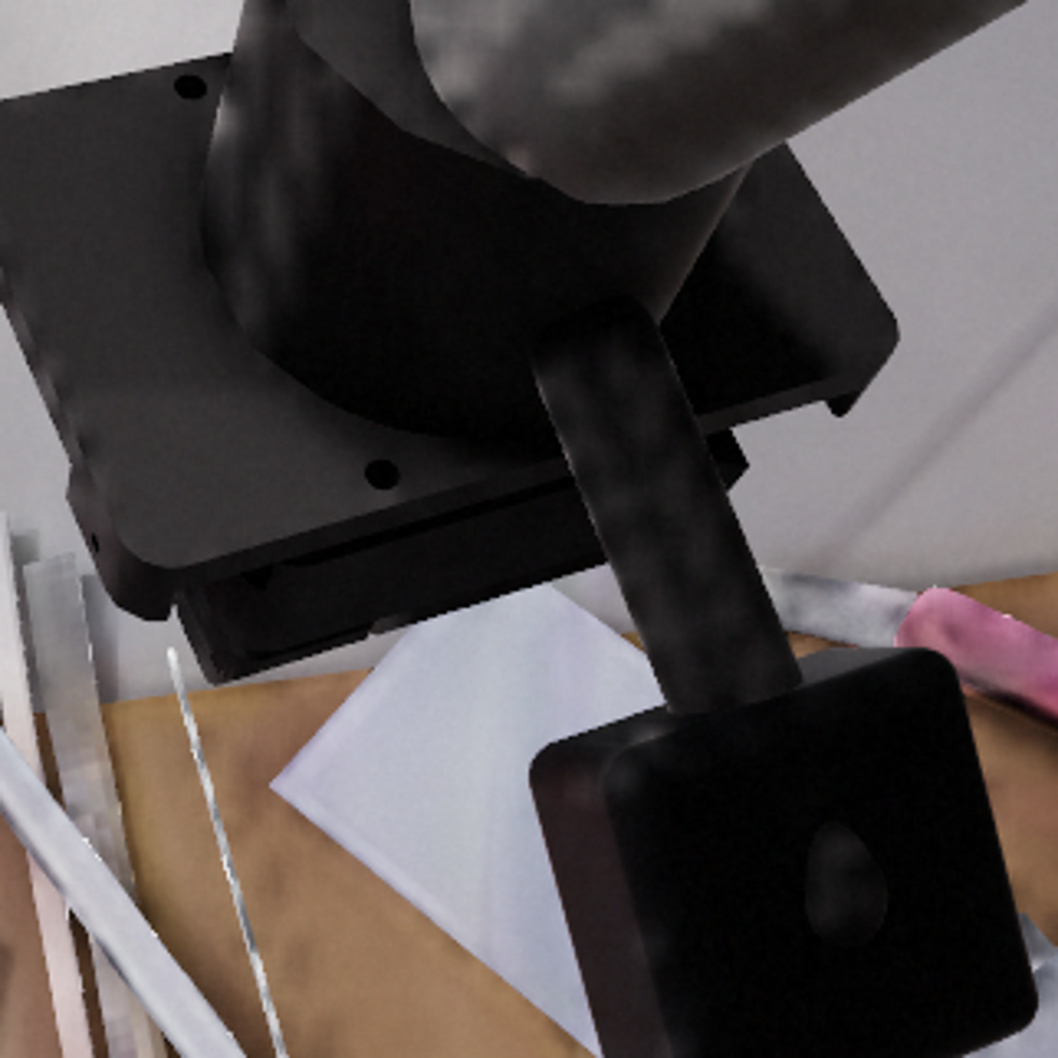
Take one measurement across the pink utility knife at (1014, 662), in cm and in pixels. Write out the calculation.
Actual span ≈ 1.7 cm
Endpoints: (995, 706), (1030, 628)
Span in the image = √((1030 - 995)² + (706 - 628)²) = 85 px
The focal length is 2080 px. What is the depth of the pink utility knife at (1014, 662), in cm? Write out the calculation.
Depth = focal length · actual span / span in the image = 2080 · 1.7 / 85 = 41.6 cm
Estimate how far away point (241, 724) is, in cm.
44.4
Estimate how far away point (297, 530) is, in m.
0.227
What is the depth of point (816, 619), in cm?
41.4
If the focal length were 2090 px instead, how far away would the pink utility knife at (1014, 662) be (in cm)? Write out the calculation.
Depth = focal length · actual span / span in the image = 2090 · 1.7 / 85 = 41.8 cm
